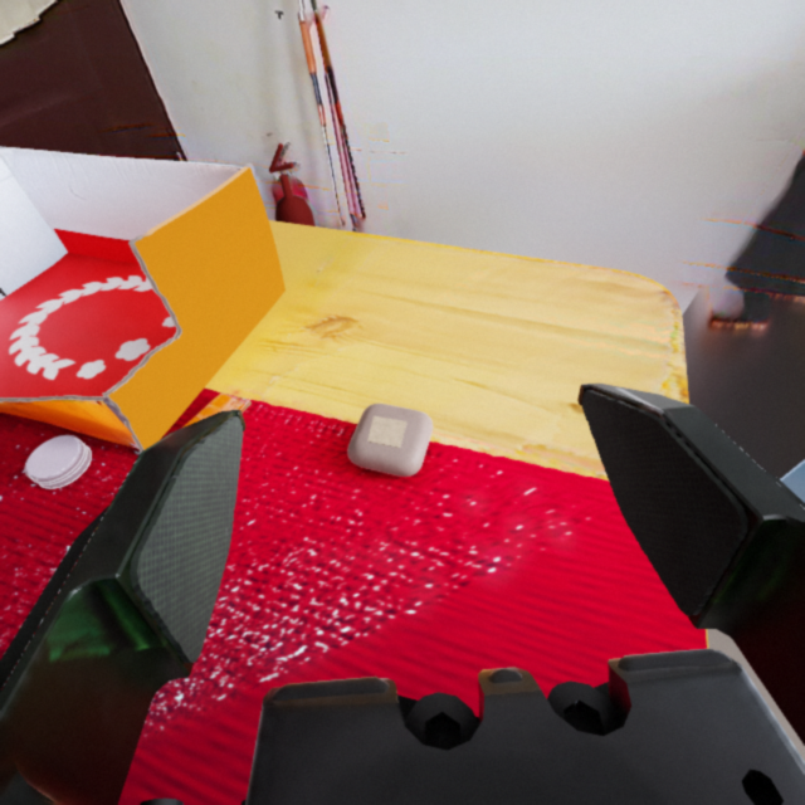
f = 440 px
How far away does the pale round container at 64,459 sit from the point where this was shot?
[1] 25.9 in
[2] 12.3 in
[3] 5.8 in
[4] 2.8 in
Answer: [2] 12.3 in
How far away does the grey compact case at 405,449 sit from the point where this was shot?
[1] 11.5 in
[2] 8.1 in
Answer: [1] 11.5 in
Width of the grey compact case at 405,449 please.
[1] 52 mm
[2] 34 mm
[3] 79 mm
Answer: [1] 52 mm
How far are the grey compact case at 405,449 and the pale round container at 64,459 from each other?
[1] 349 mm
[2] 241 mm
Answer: [2] 241 mm
